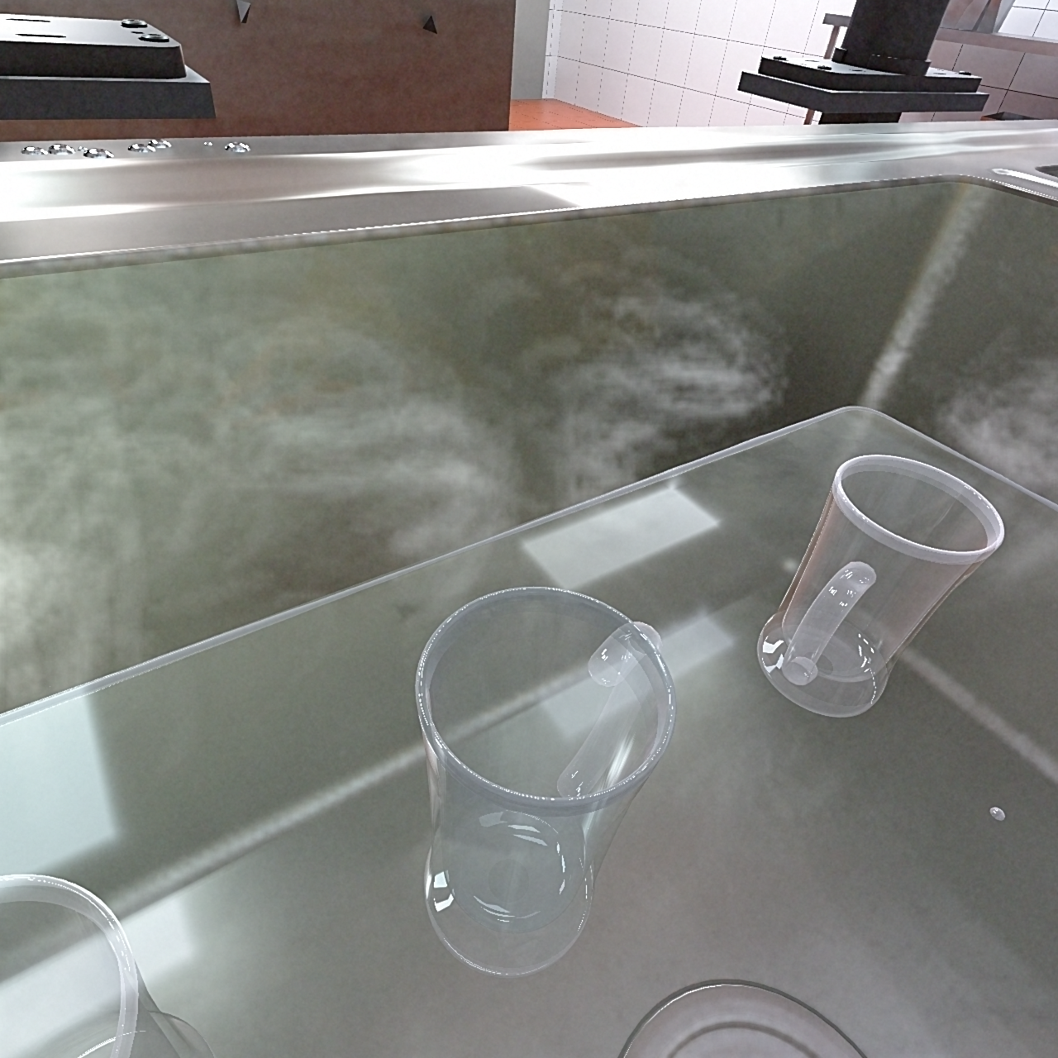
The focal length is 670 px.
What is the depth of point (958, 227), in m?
0.314
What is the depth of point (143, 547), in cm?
18.4
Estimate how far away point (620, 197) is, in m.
0.213
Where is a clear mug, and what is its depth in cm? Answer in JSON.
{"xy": [593, 809], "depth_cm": 16.8}
